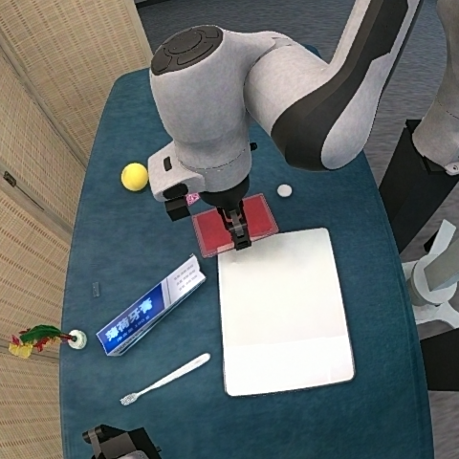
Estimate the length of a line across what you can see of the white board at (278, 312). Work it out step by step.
True span ≈ 22.3 cm
Edge pixels: (219, 321), (345, 303)
Span in pixels = √((345 - 219)² + (321 - 303)²) = 127 px
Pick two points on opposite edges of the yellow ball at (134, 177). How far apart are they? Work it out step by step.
True span ≈ 5.9 cm
Edge pixels: (134, 163), (134, 190)
Span in pixels = 190 - 163 = 27 px
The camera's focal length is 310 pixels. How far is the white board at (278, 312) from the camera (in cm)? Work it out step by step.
Distance from the camera = focal length × true span / span in pixels = 310 × 22.3 / 127 = 54.4 cm
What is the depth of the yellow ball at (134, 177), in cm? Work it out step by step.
Distance from the camera = focal length × true span / span in pixels = 310 × 5.9 / 27 = 67.7 cm
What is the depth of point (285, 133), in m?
0.248
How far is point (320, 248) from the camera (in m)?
0.565
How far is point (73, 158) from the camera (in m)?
1.198
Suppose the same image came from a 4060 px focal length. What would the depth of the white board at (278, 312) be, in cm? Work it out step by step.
Distance from the camera = focal length × true span / span in pixels = 4060 × 22.3 / 127 = 712.9 cm
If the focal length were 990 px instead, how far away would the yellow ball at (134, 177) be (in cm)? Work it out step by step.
Distance from the camera = focal length × true span / span in pixels = 990 × 5.9 / 27 = 216.3 cm
